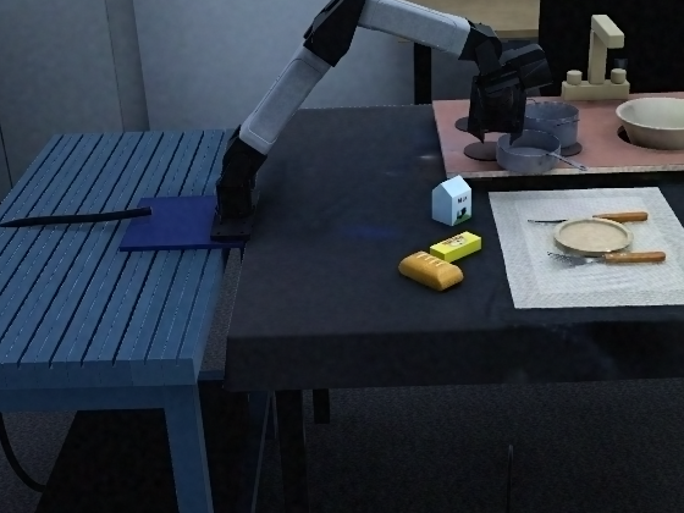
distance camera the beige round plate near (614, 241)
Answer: roughly 1.69 meters
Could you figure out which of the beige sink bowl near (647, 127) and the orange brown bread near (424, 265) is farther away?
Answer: the beige sink bowl
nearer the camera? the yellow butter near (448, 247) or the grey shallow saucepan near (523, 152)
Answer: the yellow butter
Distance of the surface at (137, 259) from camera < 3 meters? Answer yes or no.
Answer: yes
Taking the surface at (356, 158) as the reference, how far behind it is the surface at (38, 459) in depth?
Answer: roughly 0.49 meters
